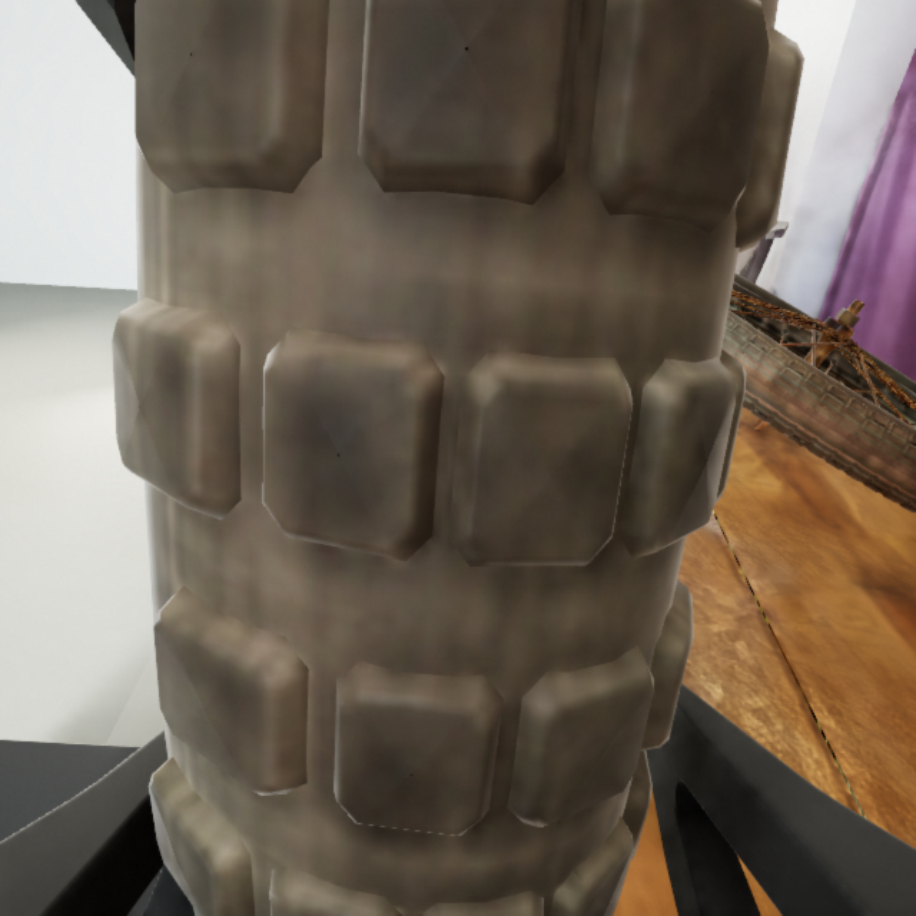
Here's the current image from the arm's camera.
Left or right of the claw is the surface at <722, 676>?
right
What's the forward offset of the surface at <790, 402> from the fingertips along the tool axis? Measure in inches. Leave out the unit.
14.0
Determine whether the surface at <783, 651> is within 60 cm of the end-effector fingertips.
yes
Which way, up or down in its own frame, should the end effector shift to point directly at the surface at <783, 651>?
down
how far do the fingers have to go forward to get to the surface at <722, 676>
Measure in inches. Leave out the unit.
10.0
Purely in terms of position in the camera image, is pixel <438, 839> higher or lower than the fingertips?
lower
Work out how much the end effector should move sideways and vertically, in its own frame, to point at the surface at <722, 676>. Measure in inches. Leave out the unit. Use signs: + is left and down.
-6.6, 8.9
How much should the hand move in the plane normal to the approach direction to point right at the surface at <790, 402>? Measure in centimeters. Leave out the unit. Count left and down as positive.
-22.6, 8.3
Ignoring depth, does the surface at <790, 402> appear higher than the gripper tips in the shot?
yes
